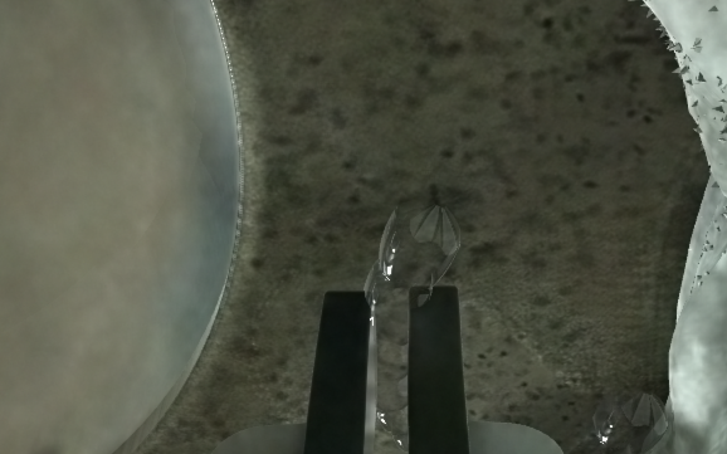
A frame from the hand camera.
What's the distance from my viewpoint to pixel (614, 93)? Its depth is about 25.0 cm.
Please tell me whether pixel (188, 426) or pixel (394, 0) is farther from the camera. I think pixel (188, 426).
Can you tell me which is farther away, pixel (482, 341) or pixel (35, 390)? Pixel (35, 390) is farther.
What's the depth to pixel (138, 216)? Maybe 38.6 cm.
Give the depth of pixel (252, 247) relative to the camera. About 28.1 cm from the camera.
